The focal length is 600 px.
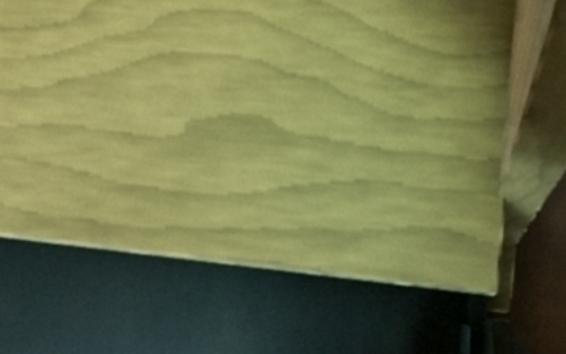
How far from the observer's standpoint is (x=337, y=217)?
77mm

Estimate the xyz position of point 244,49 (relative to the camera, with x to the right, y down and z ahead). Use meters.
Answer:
(-0.004, -0.018, 0.087)

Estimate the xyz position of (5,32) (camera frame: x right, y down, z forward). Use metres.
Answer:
(-0.037, -0.021, 0.097)

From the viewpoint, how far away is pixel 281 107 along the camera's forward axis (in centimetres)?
8.3

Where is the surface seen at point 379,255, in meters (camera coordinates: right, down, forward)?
(0.012, 0.010, 0.074)

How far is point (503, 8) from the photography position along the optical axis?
78mm

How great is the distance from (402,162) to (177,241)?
1.19 inches

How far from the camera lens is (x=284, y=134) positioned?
8.2cm

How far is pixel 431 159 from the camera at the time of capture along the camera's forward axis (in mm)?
76

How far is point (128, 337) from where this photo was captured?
11.2cm

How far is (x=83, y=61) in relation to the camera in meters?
0.09

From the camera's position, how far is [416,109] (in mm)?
78

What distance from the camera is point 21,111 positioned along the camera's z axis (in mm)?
93
